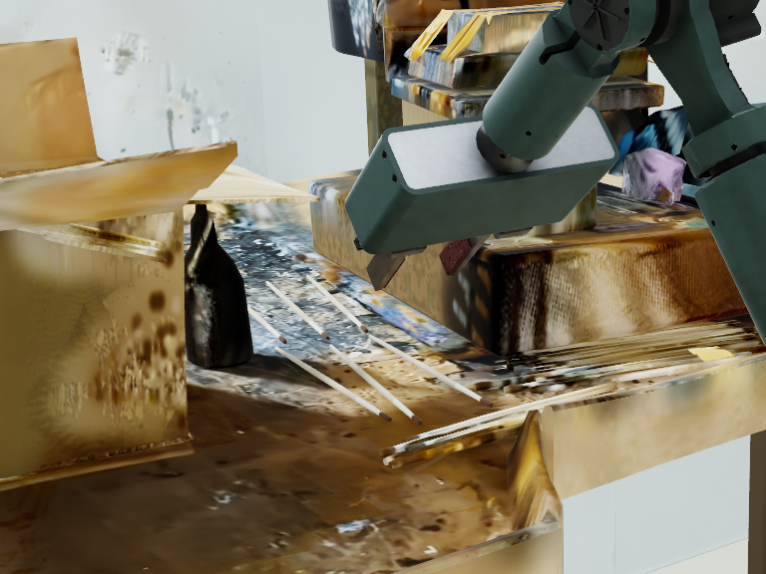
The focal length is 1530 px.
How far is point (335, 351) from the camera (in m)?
1.221
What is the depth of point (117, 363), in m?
1.009
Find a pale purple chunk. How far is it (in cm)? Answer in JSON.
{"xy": [656, 172], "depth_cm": 134.9}
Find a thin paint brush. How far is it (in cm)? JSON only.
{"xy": [457, 386], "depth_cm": 112.1}
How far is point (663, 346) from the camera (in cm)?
118.6
